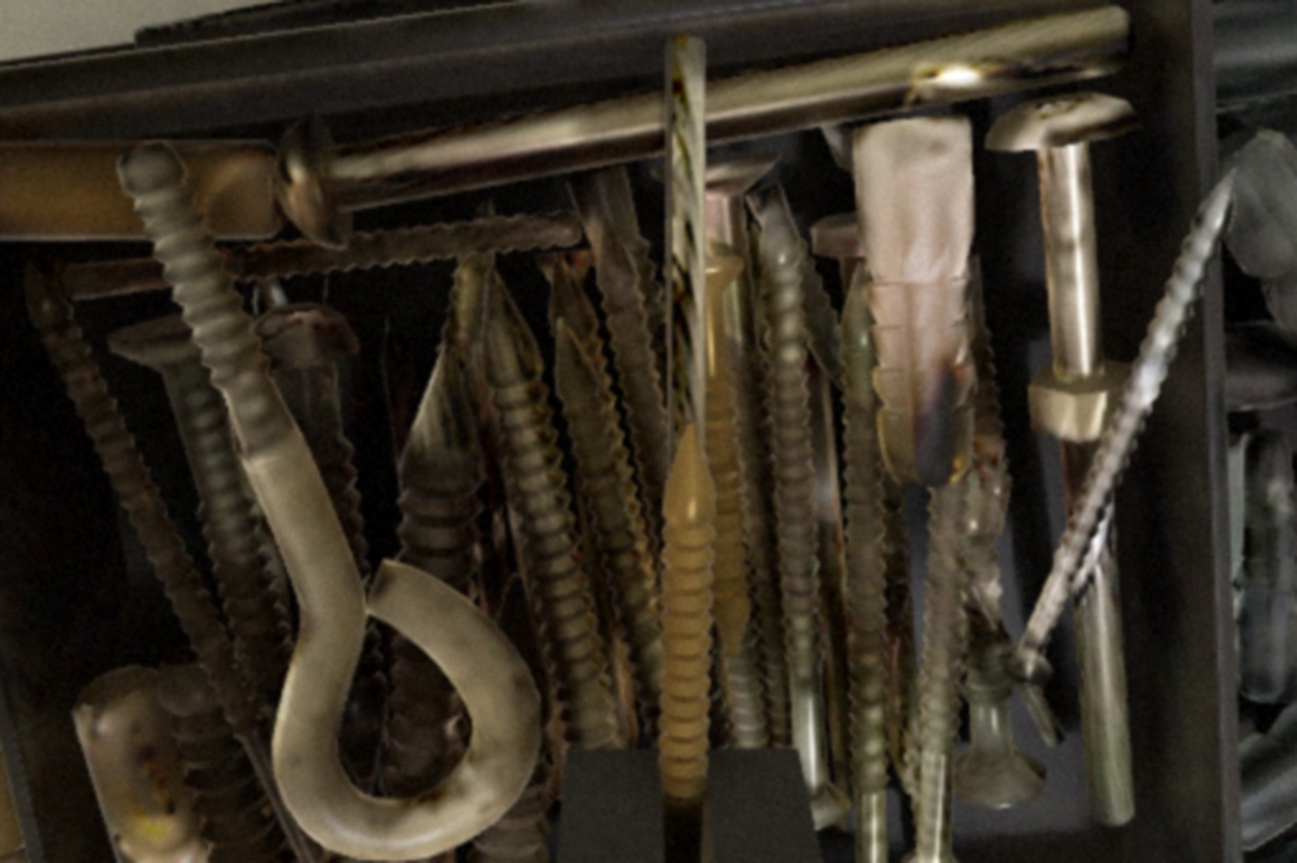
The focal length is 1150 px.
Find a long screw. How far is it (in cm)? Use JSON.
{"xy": [800, 559], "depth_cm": 10.0}
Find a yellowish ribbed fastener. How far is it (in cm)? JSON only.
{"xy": [689, 597], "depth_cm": 7.6}
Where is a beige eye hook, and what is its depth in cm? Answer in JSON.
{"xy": [460, 648], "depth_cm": 9.3}
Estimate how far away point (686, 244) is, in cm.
8.7
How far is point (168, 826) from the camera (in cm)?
10.3
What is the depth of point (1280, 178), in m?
0.090
